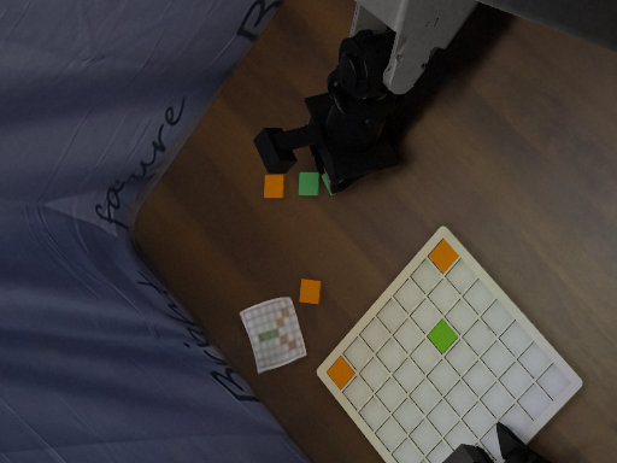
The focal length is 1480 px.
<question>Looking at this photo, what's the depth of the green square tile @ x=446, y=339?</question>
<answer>1.54 metres</answer>
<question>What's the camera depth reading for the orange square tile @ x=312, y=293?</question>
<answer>1.64 metres</answer>
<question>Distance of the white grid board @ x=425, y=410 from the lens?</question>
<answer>1.56 metres</answer>
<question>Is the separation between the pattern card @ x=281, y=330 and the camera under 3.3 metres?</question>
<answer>Yep</answer>
